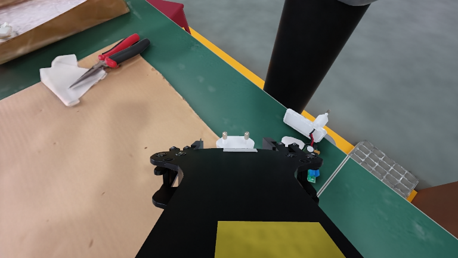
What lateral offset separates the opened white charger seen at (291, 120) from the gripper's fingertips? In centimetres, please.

8.8 centimetres to the right

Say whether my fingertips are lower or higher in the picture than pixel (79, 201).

higher

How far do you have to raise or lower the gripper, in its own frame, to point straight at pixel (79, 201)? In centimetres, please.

7.5 centimetres down

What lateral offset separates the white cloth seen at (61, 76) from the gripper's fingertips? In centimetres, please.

30.0 centimetres to the left

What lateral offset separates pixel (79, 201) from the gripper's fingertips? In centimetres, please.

18.2 centimetres to the left

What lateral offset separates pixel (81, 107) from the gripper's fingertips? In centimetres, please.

23.8 centimetres to the left

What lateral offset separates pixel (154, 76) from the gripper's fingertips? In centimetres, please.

13.6 centimetres to the left

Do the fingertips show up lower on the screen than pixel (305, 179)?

no

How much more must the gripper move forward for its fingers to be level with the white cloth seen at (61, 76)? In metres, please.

0.158 metres

